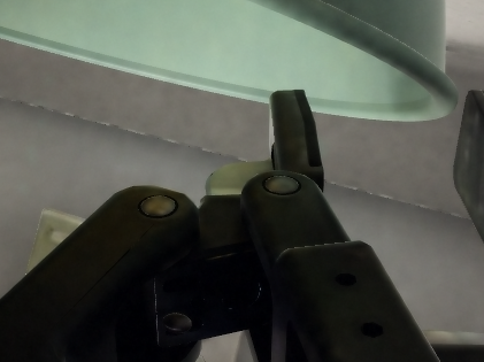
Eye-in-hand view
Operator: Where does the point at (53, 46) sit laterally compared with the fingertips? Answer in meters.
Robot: My estimate is 0.081m left.
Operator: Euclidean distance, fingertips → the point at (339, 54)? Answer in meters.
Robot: I'd put it at 0.034m.
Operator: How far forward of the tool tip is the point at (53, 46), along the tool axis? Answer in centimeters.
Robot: Roughly 7.3cm ahead of the tips.
